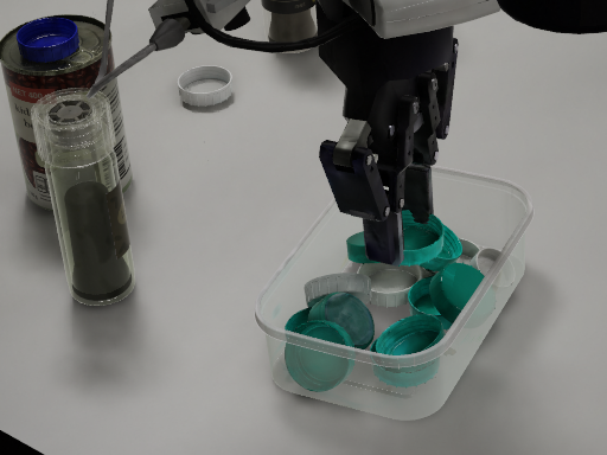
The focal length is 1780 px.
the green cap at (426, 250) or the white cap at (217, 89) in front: green cap
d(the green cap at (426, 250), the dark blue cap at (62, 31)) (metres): 0.314
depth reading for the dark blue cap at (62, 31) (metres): 1.170
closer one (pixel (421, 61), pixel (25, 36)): pixel (421, 61)
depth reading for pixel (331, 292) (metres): 1.046
